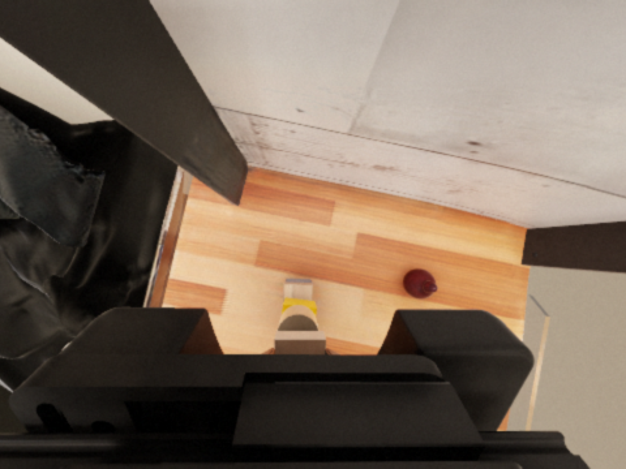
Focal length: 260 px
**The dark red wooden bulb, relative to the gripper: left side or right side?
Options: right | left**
right

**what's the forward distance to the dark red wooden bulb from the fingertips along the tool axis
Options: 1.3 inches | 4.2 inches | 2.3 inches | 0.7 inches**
4.2 inches

